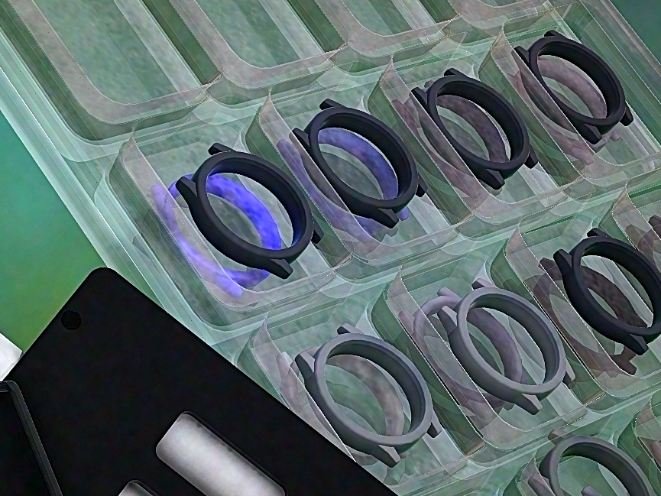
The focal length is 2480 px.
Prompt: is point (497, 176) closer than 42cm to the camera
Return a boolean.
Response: false

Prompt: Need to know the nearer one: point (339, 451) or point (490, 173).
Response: The nearer one is point (339, 451).

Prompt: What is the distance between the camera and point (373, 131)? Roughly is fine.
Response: Somewhere near 101cm.

